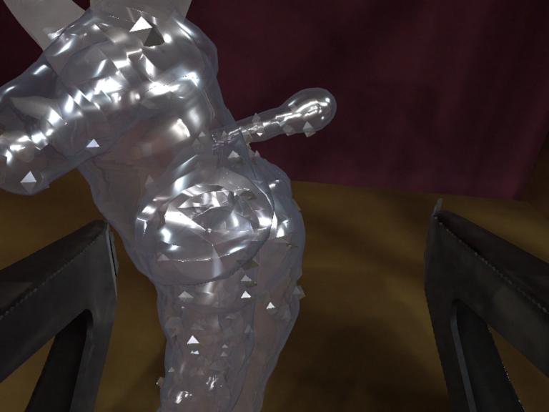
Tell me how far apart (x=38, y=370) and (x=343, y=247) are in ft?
0.399

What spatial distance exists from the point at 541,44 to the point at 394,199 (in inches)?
4.27

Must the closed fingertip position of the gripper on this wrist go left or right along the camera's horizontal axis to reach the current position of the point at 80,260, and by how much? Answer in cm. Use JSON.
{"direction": "left", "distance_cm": 3.0}

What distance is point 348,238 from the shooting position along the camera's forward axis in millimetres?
238

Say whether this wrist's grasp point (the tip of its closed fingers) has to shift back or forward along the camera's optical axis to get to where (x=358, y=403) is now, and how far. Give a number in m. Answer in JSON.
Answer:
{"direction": "forward", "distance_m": 0.044}

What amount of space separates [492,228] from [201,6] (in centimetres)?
16.7

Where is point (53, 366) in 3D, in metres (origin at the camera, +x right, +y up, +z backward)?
(-0.037, -0.027, -0.099)

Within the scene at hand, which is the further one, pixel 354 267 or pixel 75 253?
pixel 354 267

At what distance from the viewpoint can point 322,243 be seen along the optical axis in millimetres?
232

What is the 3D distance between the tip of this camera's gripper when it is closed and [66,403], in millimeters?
46

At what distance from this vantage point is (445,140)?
0.317 m

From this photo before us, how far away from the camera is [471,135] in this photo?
316mm

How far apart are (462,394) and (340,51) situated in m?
0.221

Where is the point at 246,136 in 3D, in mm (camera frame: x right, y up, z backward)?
(-6, 14, -115)

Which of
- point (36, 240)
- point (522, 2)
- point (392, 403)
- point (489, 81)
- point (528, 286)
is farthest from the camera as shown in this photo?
point (489, 81)

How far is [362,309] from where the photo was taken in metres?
0.197

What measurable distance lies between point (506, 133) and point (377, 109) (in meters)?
0.073

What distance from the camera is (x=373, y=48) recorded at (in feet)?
0.951

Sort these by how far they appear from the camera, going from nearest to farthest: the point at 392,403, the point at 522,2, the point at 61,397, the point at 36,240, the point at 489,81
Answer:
the point at 61,397, the point at 392,403, the point at 36,240, the point at 522,2, the point at 489,81

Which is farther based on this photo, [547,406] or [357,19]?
[357,19]

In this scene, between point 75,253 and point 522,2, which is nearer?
point 75,253

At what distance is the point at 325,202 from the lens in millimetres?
264

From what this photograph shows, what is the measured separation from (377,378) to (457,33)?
189 millimetres

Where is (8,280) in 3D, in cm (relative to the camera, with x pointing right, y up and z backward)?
(-3.6, -1.0, -7.9)

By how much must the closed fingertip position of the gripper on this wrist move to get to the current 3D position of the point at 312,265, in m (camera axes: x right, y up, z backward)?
(0.015, -0.015, -0.101)

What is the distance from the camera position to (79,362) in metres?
0.100

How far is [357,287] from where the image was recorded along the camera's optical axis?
209mm
